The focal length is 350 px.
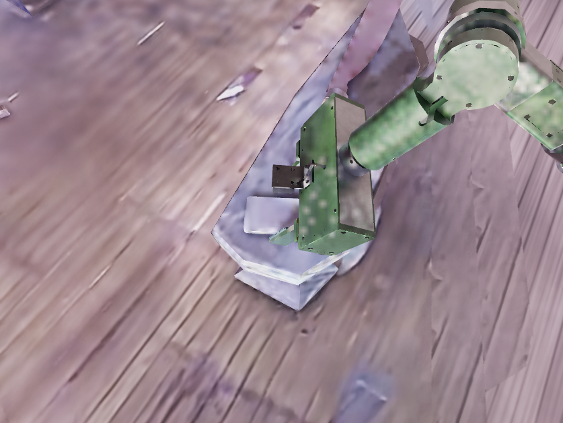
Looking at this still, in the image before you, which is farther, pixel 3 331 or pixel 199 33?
pixel 199 33

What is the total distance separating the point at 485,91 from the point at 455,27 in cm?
4.9

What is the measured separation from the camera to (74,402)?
0.492m

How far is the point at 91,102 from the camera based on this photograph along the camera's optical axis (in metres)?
0.699

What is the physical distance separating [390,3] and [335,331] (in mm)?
622

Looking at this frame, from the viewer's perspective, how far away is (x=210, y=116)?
0.684 metres

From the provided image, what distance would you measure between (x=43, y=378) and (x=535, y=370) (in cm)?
69.6

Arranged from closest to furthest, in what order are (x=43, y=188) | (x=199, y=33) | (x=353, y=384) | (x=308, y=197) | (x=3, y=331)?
(x=308, y=197), (x=353, y=384), (x=3, y=331), (x=43, y=188), (x=199, y=33)

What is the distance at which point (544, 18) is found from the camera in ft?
2.626

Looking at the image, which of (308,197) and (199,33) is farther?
(199,33)

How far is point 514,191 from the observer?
2.009 feet

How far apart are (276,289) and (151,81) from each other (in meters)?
0.507

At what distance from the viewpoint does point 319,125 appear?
1.212ft

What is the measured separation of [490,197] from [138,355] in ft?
2.079

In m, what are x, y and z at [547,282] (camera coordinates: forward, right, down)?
(0.546, 0.433, 0.115)

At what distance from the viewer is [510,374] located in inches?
19.50

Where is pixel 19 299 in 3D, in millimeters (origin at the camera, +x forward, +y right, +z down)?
(548, -391, 131)

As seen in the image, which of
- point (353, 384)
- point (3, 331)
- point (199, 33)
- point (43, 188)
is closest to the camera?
point (353, 384)

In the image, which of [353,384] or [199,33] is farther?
[199,33]

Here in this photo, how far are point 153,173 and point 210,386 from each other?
0.364 metres

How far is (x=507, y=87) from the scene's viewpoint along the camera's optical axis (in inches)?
8.58

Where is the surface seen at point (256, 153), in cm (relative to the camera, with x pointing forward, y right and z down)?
(64.9, -4.5, -11.0)

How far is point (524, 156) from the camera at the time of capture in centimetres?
64.2
